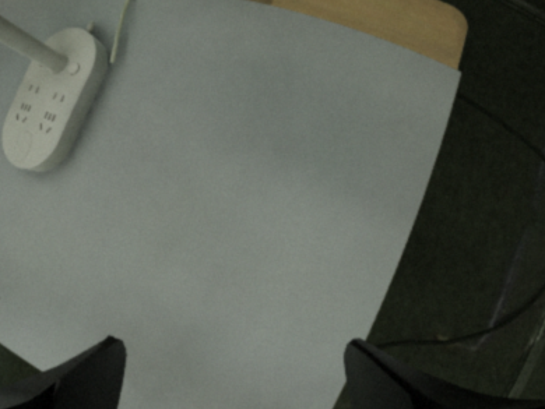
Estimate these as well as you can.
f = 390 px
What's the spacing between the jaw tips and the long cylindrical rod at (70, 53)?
About 392 millimeters.
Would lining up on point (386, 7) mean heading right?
Yep.
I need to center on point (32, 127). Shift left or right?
Left.
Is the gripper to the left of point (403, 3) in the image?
Yep.
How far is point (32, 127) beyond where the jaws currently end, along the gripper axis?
About 297 millimeters.
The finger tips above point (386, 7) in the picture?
Nope.
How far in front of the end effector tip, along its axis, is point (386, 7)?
About 366 millimeters.
